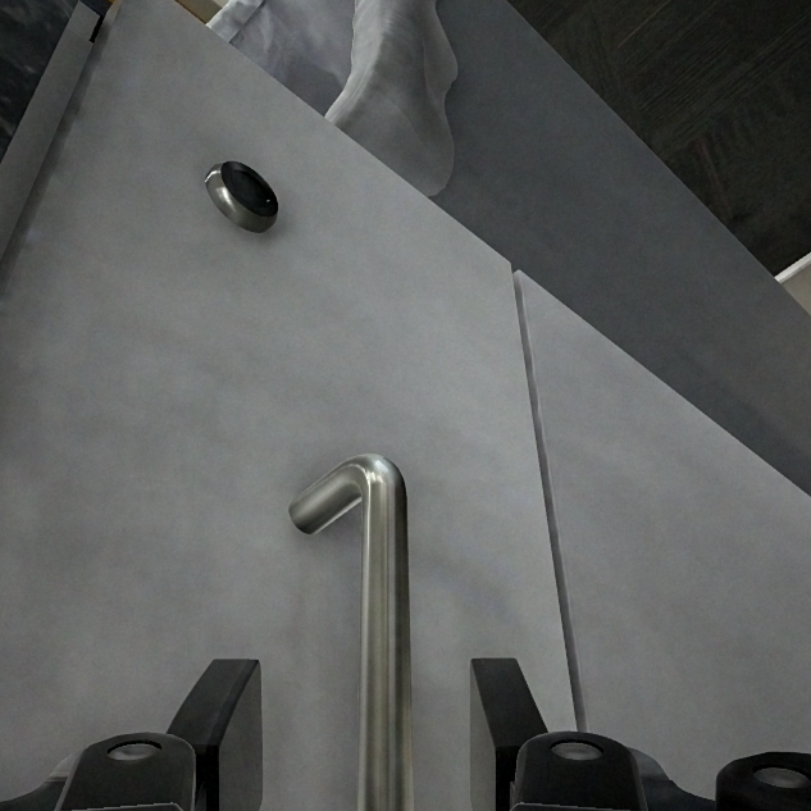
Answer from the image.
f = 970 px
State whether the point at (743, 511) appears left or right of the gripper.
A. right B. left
A
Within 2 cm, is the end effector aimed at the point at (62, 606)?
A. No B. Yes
A
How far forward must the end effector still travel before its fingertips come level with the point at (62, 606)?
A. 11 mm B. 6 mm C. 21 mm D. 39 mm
C
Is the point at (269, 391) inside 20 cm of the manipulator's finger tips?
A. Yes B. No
A
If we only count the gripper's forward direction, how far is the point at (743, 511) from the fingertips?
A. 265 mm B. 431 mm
A
